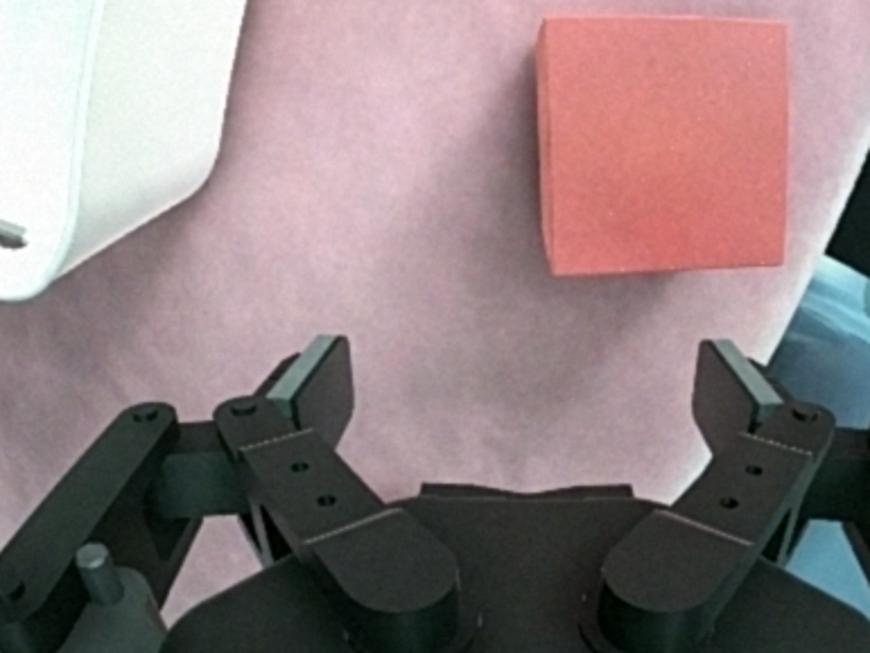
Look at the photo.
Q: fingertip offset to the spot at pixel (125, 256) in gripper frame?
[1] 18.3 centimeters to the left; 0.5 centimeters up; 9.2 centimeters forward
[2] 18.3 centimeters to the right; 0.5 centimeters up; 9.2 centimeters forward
[1]
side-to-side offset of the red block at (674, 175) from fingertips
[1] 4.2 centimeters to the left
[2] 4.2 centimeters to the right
[2]
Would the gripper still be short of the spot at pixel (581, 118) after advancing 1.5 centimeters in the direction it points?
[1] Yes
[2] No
[1]
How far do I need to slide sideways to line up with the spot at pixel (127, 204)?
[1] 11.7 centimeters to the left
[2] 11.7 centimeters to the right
[1]
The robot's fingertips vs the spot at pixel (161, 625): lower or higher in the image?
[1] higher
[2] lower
[1]
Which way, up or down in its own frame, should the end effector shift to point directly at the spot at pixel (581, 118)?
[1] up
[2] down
[1]
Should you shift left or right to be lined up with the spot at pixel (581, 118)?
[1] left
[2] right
[2]
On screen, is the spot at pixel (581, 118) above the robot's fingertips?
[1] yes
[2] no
[1]
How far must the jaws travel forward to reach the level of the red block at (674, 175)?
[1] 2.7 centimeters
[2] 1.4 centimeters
[1]
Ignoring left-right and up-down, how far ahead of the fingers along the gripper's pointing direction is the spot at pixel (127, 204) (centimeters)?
1.2 centimeters.
